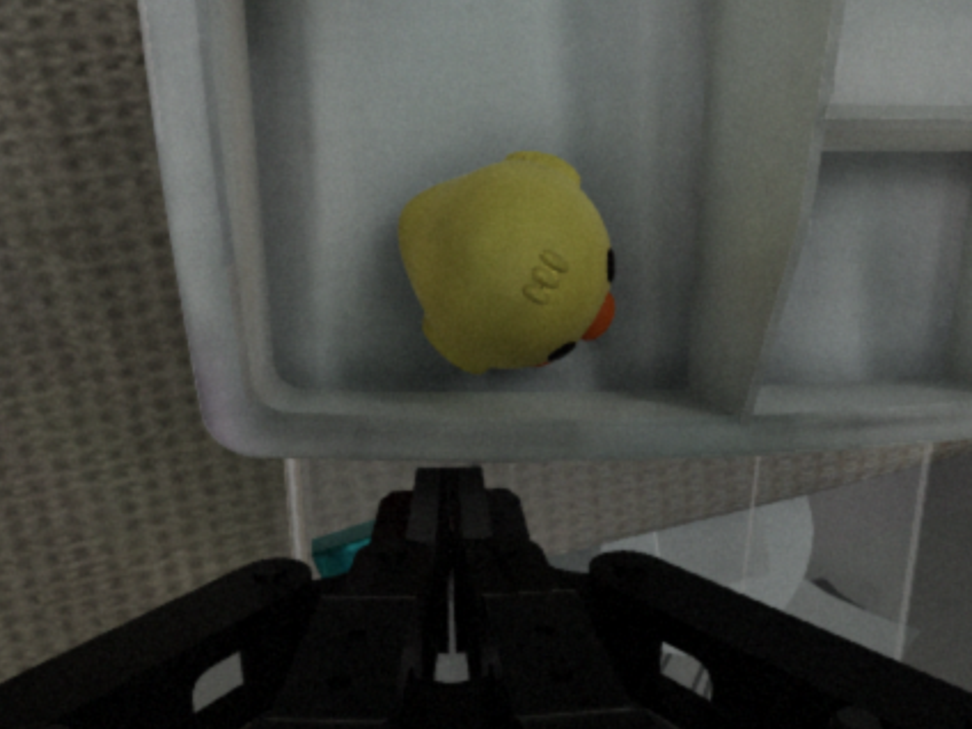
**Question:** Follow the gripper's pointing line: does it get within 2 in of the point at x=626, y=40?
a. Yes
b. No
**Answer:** b. No

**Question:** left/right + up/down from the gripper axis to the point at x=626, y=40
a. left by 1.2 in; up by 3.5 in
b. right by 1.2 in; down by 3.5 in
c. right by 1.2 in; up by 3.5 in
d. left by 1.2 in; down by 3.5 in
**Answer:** c. right by 1.2 in; up by 3.5 in

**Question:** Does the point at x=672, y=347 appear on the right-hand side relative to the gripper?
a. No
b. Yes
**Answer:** b. Yes

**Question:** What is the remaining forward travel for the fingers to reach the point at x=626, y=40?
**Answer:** 0.4 in

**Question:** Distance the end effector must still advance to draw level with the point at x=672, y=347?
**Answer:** 0.3 in

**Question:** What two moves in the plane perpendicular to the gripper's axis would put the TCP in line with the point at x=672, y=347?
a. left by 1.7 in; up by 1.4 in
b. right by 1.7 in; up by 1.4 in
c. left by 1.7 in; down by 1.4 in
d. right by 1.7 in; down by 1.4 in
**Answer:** b. right by 1.7 in; up by 1.4 in

